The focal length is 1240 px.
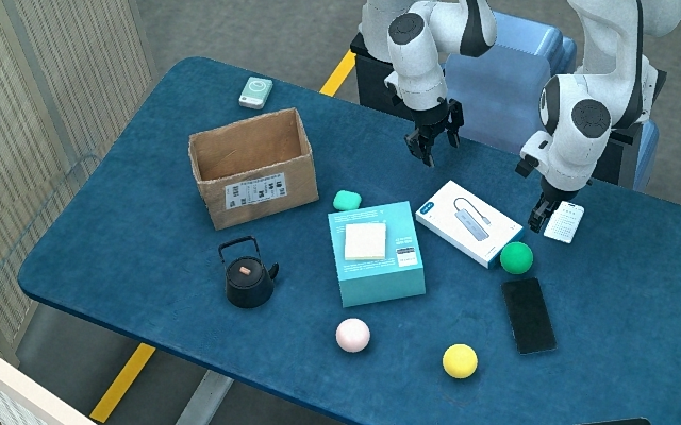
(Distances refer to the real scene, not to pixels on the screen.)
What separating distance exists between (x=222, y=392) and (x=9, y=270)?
0.626m

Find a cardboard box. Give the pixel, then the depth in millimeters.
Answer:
(275, 171), 2449 millimeters

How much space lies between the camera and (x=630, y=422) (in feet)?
3.739

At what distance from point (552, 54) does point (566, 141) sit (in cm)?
64.2

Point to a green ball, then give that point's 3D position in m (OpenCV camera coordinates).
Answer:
[512, 252], at (0.330, 0.077, 2.373)

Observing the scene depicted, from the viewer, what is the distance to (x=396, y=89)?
241.1 cm

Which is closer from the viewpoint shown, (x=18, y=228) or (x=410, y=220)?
(x=410, y=220)

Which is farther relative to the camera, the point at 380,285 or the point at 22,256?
the point at 22,256

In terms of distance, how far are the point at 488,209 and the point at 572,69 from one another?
0.569m

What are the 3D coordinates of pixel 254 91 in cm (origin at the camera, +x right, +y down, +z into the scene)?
(-19.0, -26.8, 274.0)

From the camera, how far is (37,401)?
119.3cm

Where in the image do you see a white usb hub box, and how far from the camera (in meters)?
(466, 209), 2.486 meters

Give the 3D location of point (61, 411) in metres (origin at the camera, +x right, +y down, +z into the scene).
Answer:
(-0.267, 0.191, 1.183)

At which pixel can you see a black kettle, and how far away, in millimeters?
[262,292], 2404 millimeters

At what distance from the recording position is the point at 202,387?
10.332 feet

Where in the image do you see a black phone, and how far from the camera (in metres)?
(535, 316), 2.342 metres

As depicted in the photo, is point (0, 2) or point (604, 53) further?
point (0, 2)

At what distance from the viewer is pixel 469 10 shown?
7.497 ft

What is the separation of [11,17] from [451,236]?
1.232m

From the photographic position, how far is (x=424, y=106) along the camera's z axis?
236.9 centimetres

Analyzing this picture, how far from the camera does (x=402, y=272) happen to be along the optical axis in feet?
7.650

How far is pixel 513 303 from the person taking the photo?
2363 mm
